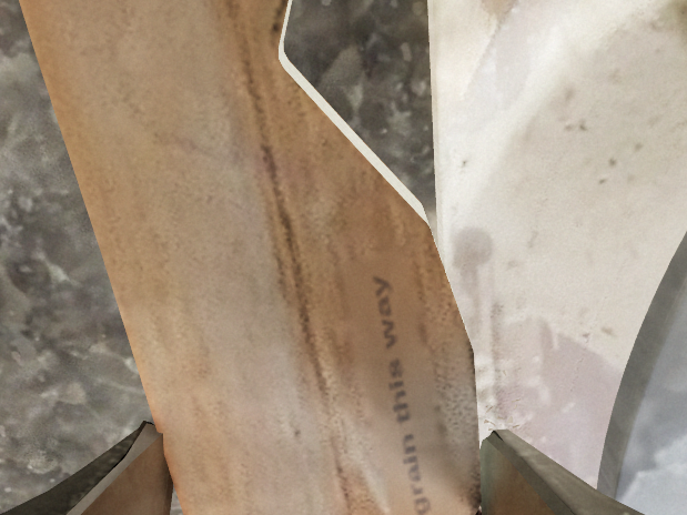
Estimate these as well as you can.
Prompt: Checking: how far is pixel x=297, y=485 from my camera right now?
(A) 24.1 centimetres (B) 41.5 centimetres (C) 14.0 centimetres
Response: (C)

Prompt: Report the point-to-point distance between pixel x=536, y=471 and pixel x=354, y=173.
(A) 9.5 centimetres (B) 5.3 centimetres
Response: (B)

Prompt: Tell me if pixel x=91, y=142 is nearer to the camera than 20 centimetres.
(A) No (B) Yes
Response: (B)

